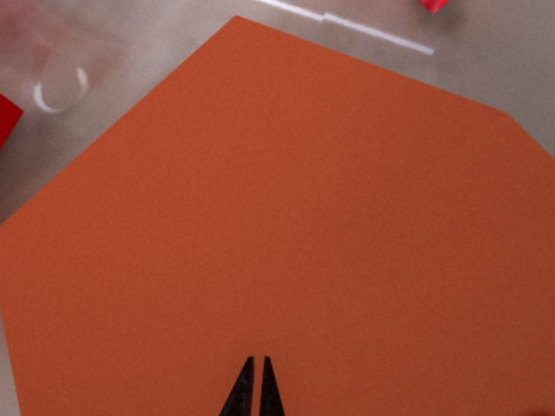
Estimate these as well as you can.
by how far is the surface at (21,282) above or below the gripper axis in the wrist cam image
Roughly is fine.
The surface at (21,282) is 1 cm up.
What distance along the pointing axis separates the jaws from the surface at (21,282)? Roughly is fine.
3 cm ahead.
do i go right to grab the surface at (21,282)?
no
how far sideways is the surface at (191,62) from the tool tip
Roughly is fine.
4 cm left or so.
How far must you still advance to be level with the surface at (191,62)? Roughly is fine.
11 cm along the approach axis.
